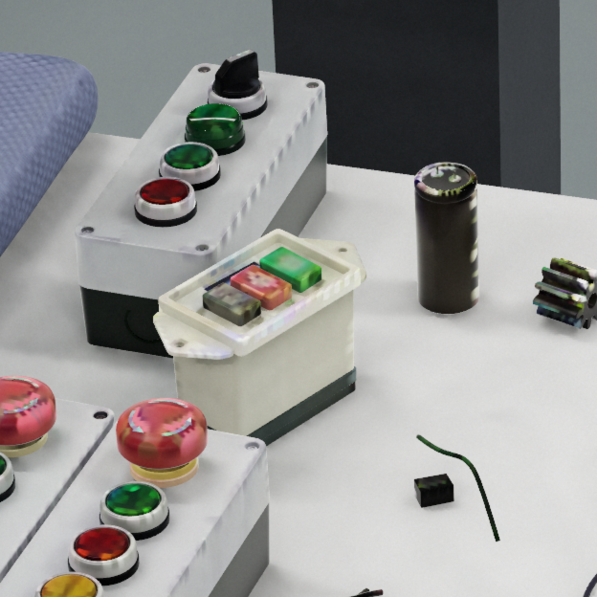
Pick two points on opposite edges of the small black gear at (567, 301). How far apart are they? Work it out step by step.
Physical size ≈ 3.1 cm
Edges: (560, 322), (580, 264)
Size in the image = √((580 - 560)² + (322 - 264)²) = 61 px
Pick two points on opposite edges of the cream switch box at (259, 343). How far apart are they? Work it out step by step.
Physical size ≈ 9.7 cm
Edges: (177, 392), (356, 287)
Size in the image = √((356 - 177)² + (392 - 287)²) = 208 px
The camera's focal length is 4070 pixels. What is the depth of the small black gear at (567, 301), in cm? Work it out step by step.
Distance from the camera = focal length · physical size / size in the image = 4070 · 3.1 / 61 = 206.8 cm
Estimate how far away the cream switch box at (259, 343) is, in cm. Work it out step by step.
Distance from the camera = focal length · physical size / size in the image = 4070 · 9.7 / 208 = 189.8 cm
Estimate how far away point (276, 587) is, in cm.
180.3
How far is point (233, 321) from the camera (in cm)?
185.9
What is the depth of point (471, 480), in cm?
186.8
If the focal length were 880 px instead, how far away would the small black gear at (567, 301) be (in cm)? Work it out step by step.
Distance from the camera = focal length · physical size / size in the image = 880 · 3.1 / 61 = 44.7 cm
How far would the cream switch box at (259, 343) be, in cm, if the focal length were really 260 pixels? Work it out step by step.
Distance from the camera = focal length · physical size / size in the image = 260 · 9.7 / 208 = 12.1 cm
